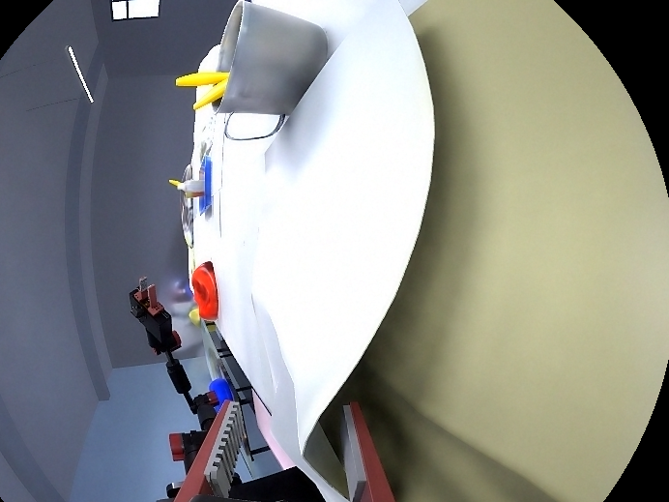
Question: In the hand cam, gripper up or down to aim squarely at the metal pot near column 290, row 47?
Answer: up

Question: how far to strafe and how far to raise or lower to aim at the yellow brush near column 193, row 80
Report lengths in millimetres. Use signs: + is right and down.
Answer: [-129, -270]

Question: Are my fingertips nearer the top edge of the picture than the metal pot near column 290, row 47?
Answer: no

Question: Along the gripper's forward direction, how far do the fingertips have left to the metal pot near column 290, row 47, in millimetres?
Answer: 121

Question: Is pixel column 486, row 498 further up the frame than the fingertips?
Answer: no

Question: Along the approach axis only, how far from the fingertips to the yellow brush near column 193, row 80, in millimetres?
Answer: 192

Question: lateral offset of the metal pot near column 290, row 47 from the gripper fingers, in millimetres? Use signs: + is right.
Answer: -6

